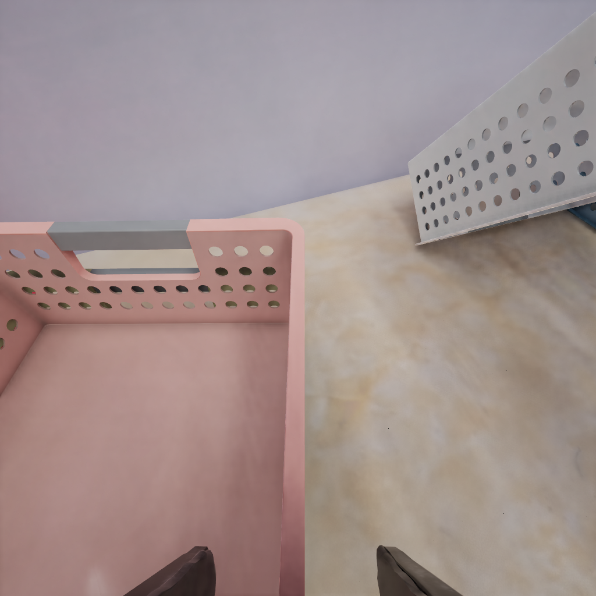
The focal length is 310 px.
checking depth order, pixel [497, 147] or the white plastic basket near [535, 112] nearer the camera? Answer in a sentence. Of the white plastic basket near [535, 112] and pixel [497, 147], the one nearer the lens is the white plastic basket near [535, 112].
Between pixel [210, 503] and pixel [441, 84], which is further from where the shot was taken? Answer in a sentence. Between pixel [441, 84] and pixel [210, 503], the more distant from the lens is pixel [441, 84].
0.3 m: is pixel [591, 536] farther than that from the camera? no
